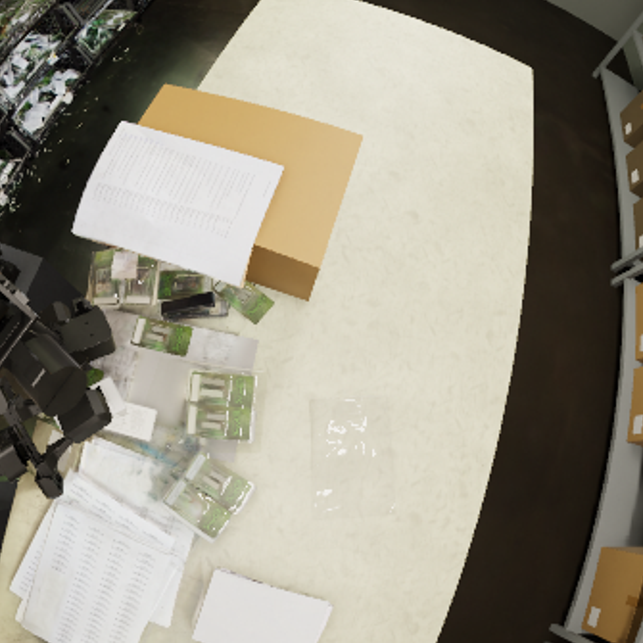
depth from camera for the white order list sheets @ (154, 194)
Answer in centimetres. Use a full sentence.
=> From the viewpoint of this photo, the white order list sheets @ (154, 194) is 63.8 centimetres away.
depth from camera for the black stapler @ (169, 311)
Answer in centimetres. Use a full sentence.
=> From the viewpoint of this photo, the black stapler @ (169, 311) is 72.9 centimetres away.
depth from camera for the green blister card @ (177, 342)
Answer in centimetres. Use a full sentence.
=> From the viewpoint of this photo, the green blister card @ (177, 342) is 74.2 centimetres away.
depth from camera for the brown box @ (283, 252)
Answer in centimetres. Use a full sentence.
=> From the viewpoint of this photo, the brown box @ (283, 252) is 64.7 centimetres away.
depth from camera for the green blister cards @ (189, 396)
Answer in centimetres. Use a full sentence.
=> From the viewpoint of this photo, the green blister cards @ (189, 396) is 68.8 centimetres away.
